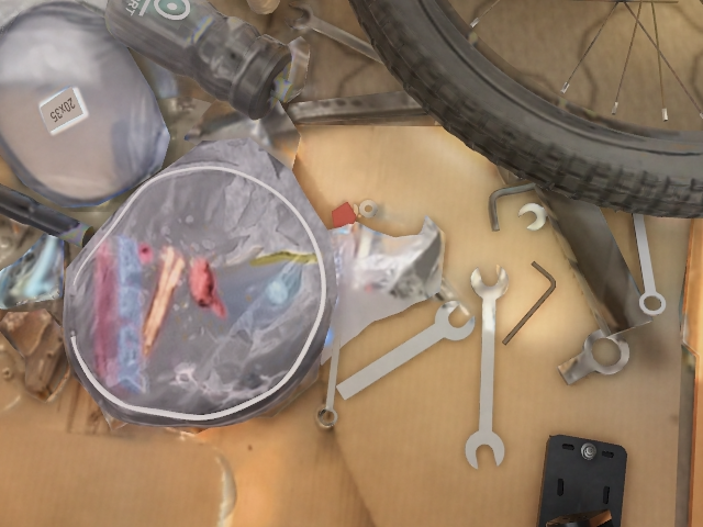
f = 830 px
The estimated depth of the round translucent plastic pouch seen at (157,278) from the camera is 77.8 cm.
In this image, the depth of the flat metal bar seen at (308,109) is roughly 83.1 cm.
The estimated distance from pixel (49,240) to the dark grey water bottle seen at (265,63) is 27.3 cm.
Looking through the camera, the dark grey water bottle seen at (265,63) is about 74.4 cm away.
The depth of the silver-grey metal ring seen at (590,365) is 75.9 cm.
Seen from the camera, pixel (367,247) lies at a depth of 78.4 cm.
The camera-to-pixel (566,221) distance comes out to 76.4 cm.
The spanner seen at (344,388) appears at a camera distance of 76.6 cm.
